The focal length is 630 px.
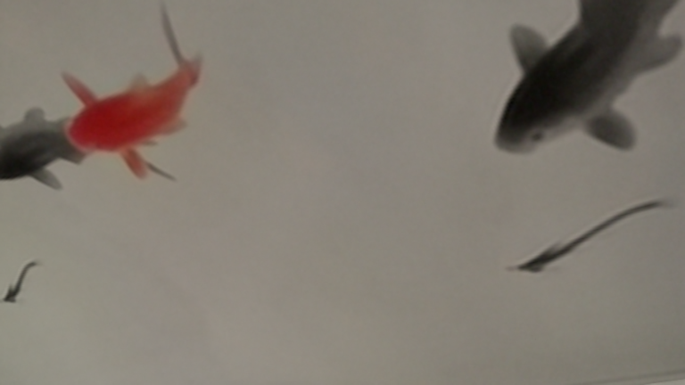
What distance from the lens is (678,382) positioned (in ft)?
1.103
